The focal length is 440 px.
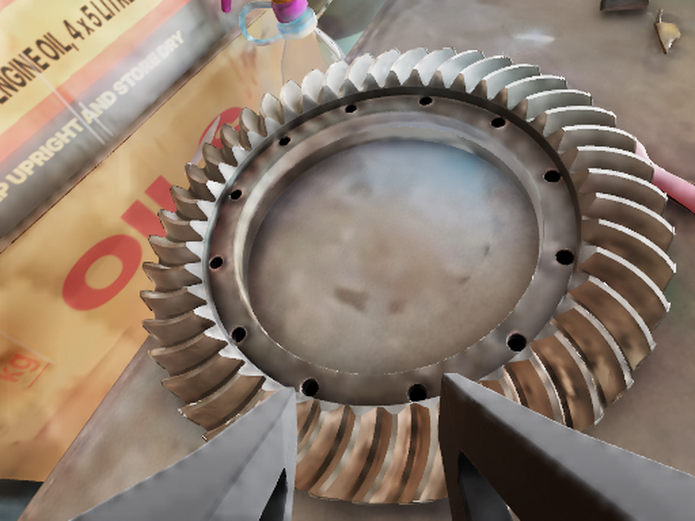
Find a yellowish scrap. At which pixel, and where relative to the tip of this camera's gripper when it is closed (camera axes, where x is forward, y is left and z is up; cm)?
(667, 35), offset (21.4, -21.6, 18.4)

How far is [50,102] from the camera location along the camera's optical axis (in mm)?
379

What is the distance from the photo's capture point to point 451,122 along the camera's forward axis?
0.28 m

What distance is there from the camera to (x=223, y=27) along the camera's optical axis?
0.49 metres

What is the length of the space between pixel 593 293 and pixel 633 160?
0.08m

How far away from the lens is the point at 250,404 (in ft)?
0.64

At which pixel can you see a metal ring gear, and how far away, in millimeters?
(602,261), 193 millimeters

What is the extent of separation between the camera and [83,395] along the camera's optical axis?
50.6 centimetres

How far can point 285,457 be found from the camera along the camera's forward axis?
0.07 meters

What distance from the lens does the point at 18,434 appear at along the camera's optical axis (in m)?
0.46

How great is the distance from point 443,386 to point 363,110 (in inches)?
9.66

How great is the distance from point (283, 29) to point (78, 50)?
7.19 inches

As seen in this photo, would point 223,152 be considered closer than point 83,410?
Yes

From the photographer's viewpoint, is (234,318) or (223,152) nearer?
(234,318)

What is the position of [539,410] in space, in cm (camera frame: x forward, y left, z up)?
(17.5, -7.7, -6.0)

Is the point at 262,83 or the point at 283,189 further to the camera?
the point at 262,83

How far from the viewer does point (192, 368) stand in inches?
8.88

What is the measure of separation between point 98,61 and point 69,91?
0.04 m

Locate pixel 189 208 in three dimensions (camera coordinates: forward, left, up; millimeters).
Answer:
(269, 97, 32)
